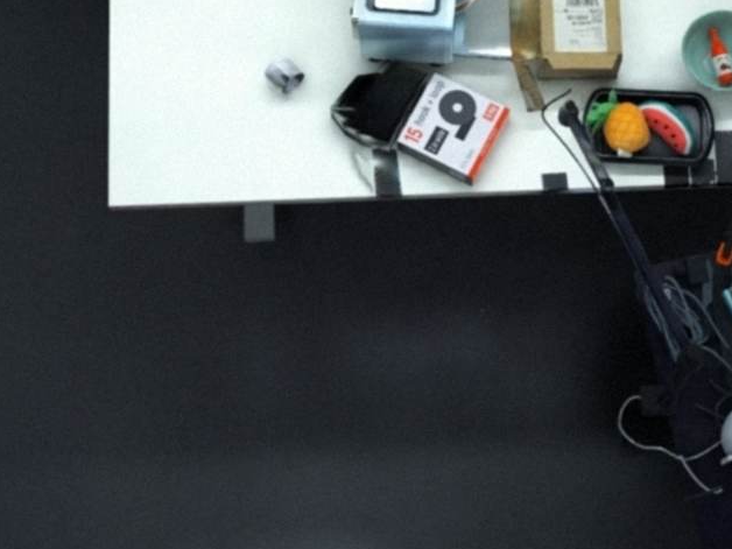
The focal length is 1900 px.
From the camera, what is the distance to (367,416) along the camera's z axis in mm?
4364

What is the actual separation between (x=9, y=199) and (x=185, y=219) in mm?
421

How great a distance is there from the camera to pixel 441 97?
12.085 ft

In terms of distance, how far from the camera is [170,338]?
442.6 centimetres

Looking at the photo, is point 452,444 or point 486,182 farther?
point 452,444

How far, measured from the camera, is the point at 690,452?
359.0cm

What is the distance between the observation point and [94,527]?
4.317 m

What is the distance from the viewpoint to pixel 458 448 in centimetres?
433.9

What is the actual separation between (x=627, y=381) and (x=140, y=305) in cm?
114.2

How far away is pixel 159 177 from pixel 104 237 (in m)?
0.812

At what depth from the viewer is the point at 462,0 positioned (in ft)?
12.273

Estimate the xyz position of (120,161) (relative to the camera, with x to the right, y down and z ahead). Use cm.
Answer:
(-47.9, -22.1, 372.8)

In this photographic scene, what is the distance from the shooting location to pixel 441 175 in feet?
12.144

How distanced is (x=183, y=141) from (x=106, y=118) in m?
0.884

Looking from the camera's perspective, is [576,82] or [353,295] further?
[353,295]

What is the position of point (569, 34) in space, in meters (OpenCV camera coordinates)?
(0.391, -0.462, 3.643)

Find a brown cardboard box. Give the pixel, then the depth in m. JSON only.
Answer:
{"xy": [574, 28], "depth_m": 3.646}
